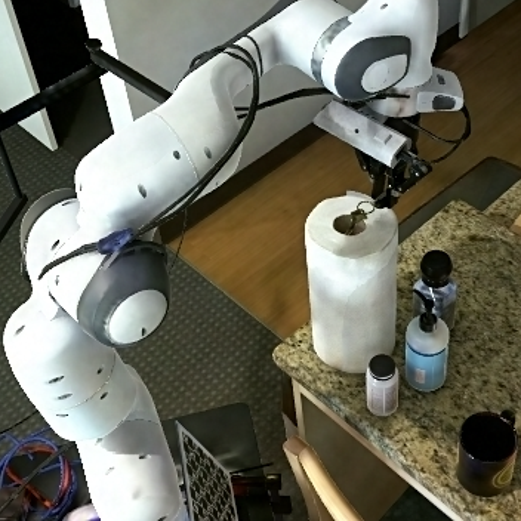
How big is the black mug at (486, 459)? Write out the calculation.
True size ~ 12.3 cm
Edges: (486, 411), (486, 496)
Size in pixels = 496 - 411 = 85 px
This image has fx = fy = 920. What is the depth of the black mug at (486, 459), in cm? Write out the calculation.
Depth = focal length * true size / size in pixels = 920 * 12.3 / 85 = 133.1 cm
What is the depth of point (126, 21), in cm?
252.3
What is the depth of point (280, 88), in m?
3.154
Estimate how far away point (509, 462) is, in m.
1.292
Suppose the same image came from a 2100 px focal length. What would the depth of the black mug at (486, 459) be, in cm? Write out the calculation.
Depth = focal length * true size / size in pixels = 2100 * 12.3 / 85 = 303.9 cm
